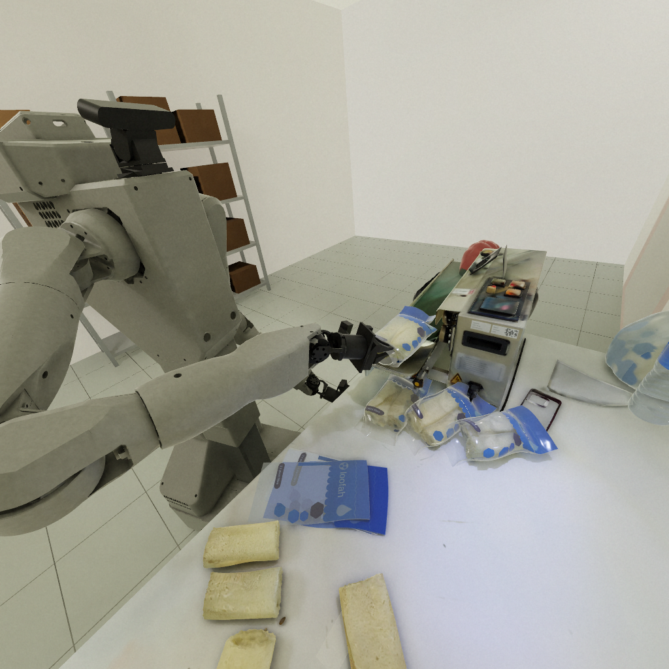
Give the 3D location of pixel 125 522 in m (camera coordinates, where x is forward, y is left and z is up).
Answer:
(1.414, 1.055, -0.949)

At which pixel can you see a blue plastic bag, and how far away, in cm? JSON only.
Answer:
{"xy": [282, 491], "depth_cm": 63.6}

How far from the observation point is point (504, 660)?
0.409 m

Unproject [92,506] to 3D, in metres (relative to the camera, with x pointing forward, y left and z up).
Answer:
(1.499, 1.297, -0.923)

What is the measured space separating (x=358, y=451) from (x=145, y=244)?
2.261 feet

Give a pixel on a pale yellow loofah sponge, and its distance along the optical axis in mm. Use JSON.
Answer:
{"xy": [255, 589], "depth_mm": 474}

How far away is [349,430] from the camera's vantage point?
0.767m

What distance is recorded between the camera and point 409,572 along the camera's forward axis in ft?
1.650

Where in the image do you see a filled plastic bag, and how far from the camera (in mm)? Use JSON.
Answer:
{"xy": [409, 338], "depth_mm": 720}

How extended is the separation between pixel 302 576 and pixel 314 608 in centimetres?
5.0

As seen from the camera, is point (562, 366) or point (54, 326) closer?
point (54, 326)

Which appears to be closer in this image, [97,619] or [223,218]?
[223,218]

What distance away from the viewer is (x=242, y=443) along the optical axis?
1.095 m

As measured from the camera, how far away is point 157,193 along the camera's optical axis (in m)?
0.594

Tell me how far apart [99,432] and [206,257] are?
1.725ft

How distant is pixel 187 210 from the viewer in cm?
66.8

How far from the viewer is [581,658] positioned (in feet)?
1.322

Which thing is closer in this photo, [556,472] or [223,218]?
[556,472]

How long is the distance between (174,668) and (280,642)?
0.544 ft

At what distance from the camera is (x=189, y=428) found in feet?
1.284
